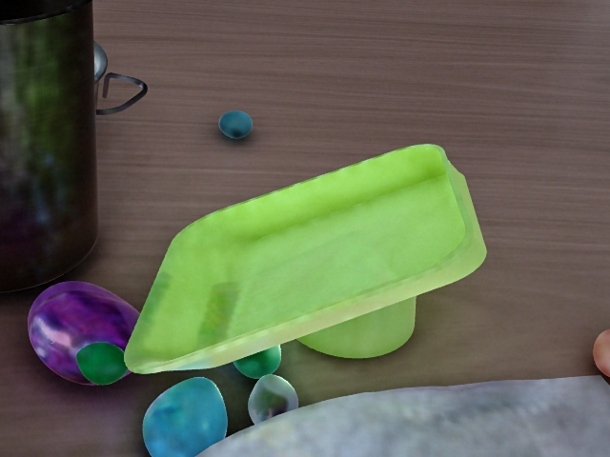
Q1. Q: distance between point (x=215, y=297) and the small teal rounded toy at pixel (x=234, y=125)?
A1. 13.5 cm

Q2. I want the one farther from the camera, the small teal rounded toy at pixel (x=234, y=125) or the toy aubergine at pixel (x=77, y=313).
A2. the small teal rounded toy

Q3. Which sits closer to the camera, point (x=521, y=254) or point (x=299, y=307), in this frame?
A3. point (x=299, y=307)

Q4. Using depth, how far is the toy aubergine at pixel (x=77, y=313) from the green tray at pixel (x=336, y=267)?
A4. 7.8 cm

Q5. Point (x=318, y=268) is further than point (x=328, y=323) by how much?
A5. 4.4 cm

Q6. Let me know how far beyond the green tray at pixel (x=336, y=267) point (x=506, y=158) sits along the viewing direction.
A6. 13.1 cm

